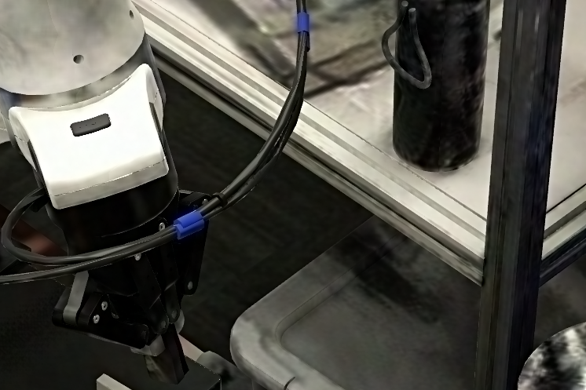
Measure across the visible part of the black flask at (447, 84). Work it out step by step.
Actual span ≈ 8.2 cm
Opposite edges: (394, 82), (484, 87)
Span in the image = √((484 − 394)² + (87 − 82)²) = 90 px
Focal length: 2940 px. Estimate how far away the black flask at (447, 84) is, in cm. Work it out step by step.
Distance from the camera = focal length × actual span / span in the image = 2940 × 8.2 / 90 = 267.9 cm
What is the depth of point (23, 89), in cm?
154.2
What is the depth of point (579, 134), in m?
2.740
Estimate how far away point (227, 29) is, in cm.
285.3
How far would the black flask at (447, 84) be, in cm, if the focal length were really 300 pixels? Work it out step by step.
Distance from the camera = focal length × actual span / span in the image = 300 × 8.2 / 90 = 27.3 cm
